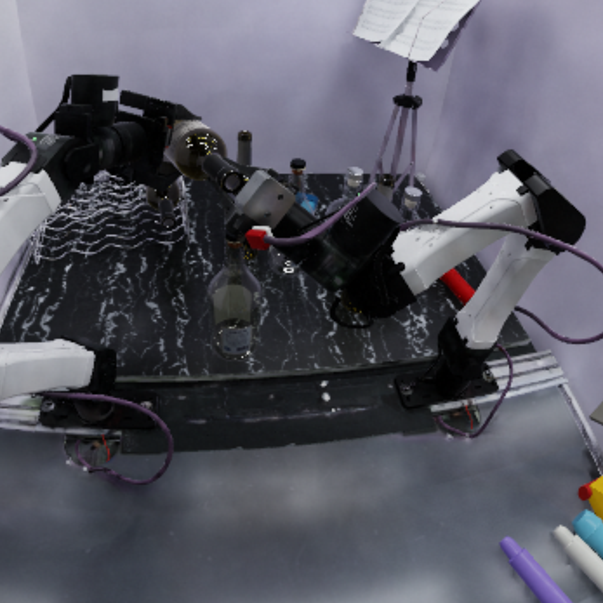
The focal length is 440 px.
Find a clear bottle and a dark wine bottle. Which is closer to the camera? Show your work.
Clear bottle: at (237, 334), depth ≈ 69.8 cm
Dark wine bottle: at (192, 157), depth ≈ 55.9 cm
Depths: 55.9 < 69.8
Closer: dark wine bottle
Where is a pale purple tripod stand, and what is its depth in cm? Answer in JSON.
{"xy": [417, 101], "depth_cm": 94.7}
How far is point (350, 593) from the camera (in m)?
0.431
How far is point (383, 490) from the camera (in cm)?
55.1
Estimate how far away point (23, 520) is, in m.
0.494
